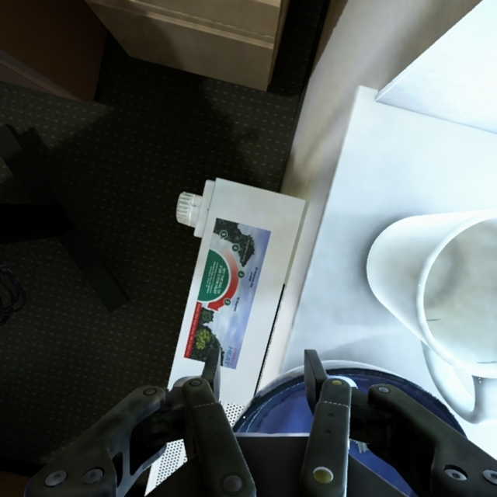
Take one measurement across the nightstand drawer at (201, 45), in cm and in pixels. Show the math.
Real size ≈ 38.5 cm
Opposite edges: (101, 21), (270, 63)
Size in the image = √((270 - 101)² + (63 - 21)²) = 174 px
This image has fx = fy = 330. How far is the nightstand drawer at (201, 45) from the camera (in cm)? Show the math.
Depth = focal length · real size / size in the image = 330 · 38.5 / 174 = 73.0 cm
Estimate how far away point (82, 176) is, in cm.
103.3
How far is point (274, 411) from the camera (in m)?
0.274
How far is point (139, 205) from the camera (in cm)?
104.2
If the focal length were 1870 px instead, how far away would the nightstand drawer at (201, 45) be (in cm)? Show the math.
Depth = focal length · real size / size in the image = 1870 · 38.5 / 174 = 413.8 cm
